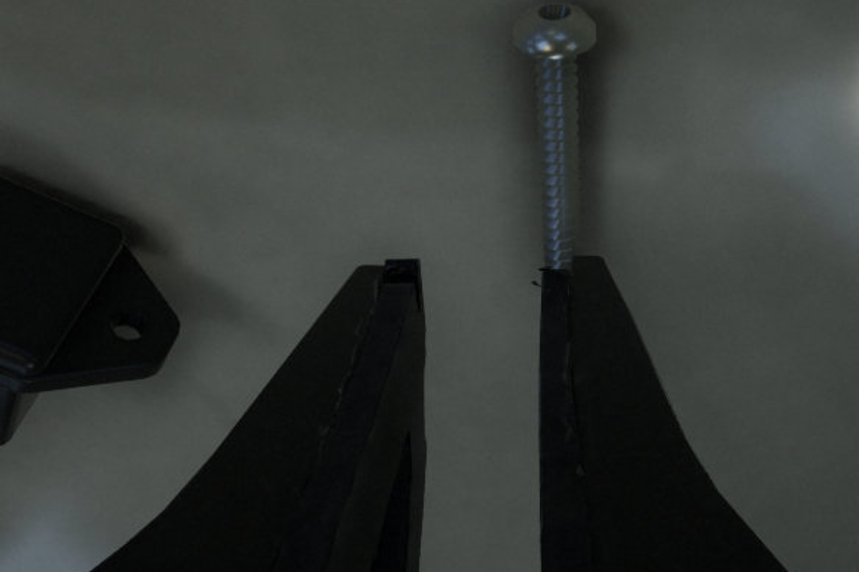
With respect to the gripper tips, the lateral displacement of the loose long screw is five millimetres to the right.
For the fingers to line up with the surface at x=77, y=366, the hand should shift forty-three millimetres to the left.
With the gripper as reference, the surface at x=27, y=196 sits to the left.
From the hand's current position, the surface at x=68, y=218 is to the left.
